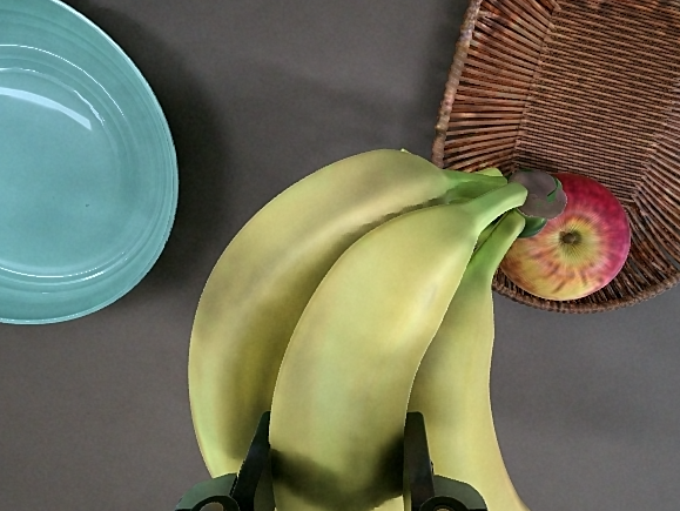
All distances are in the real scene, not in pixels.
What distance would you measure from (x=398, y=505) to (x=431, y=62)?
24.4cm

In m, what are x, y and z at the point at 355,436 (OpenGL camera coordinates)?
(0.004, -0.047, -0.119)

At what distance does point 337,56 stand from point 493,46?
95mm

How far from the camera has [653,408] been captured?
0.347m

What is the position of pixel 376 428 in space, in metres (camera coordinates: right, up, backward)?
(0.010, -0.047, -0.124)

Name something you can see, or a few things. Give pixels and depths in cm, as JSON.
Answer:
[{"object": "brown wicker basket", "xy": [558, 120], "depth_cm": 27.6}]

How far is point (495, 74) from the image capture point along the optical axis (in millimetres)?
266

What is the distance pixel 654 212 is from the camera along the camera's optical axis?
287mm

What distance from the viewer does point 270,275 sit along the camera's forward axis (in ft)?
0.451

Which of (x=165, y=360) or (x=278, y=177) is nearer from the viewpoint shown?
(x=278, y=177)

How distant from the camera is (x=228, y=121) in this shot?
29.2 centimetres

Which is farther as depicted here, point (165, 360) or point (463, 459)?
point (165, 360)

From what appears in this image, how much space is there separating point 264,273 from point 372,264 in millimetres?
34

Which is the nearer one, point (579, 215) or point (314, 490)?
point (314, 490)

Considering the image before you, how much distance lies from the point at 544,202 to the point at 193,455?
32.9 cm

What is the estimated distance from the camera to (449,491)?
11.4 cm

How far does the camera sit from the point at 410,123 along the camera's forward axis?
11.32 inches

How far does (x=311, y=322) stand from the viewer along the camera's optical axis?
0.126m
